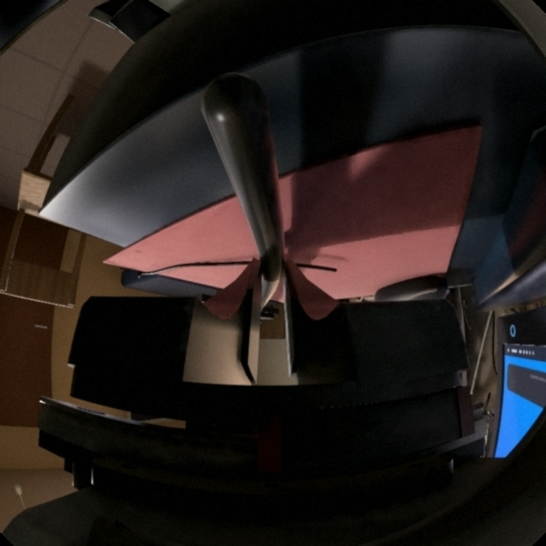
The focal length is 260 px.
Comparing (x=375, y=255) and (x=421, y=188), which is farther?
(x=375, y=255)

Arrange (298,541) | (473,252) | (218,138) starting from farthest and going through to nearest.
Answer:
(473,252)
(218,138)
(298,541)

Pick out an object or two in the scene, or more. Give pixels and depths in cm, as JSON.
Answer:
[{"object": "long dark bar", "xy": [243, 157], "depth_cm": 4.6}]

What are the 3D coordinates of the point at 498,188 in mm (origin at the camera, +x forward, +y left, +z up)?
(77, -97, 36)

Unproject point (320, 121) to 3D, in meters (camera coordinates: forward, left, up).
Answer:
(0.061, -0.013, 0.041)

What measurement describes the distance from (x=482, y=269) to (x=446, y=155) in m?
0.164

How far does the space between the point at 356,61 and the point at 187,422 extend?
0.106 metres

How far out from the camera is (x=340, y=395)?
28 mm

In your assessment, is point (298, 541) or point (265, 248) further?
point (265, 248)

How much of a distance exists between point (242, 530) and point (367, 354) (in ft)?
0.084

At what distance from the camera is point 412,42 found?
33 millimetres

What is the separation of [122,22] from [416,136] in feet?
0.895

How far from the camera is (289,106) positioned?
0.057 m

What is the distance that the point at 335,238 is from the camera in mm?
136

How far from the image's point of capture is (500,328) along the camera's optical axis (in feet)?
0.769

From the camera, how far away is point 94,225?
119 mm

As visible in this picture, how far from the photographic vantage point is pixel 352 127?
6.2 cm

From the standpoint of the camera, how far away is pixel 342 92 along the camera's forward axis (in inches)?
2.00
